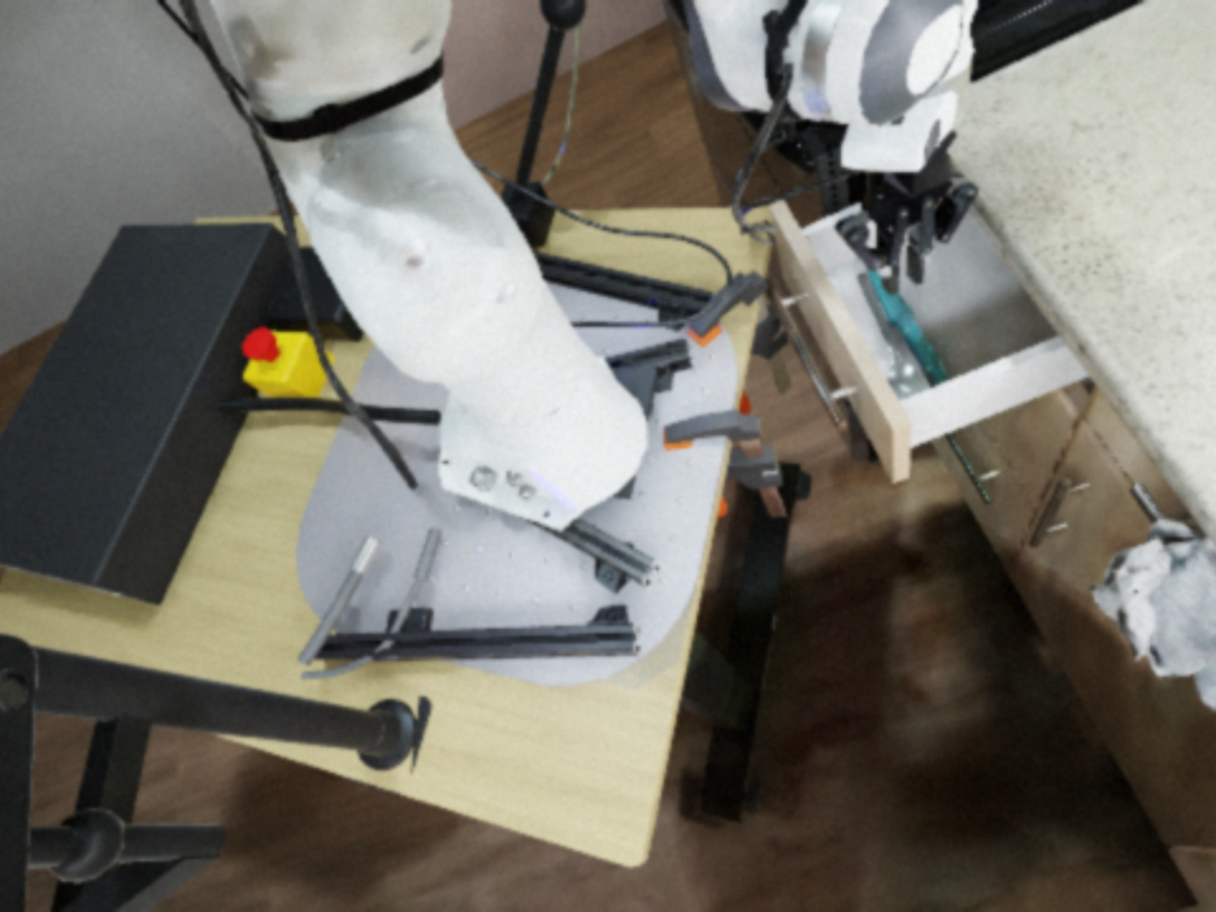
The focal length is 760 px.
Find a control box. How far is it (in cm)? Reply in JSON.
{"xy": [120, 515], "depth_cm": 82.9}
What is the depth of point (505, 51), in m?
2.246
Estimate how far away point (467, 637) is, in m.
0.709
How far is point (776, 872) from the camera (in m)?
1.298
